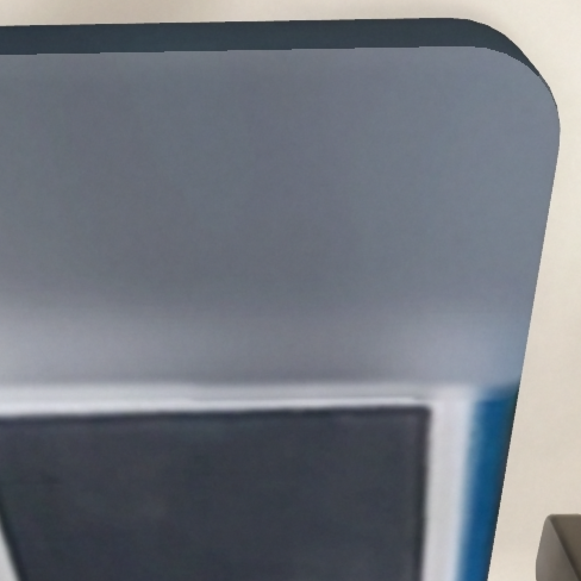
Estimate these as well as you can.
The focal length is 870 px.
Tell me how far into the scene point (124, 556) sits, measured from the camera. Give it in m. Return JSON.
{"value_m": 0.101}
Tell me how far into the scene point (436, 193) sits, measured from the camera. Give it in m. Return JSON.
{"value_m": 0.077}
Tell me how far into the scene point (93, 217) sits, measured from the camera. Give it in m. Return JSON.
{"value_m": 0.078}
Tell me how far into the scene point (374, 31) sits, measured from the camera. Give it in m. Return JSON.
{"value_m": 0.074}
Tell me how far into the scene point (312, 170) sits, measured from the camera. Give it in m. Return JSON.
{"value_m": 0.076}
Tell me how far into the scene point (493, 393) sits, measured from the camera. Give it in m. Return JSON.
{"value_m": 0.089}
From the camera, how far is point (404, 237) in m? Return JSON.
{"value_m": 0.079}
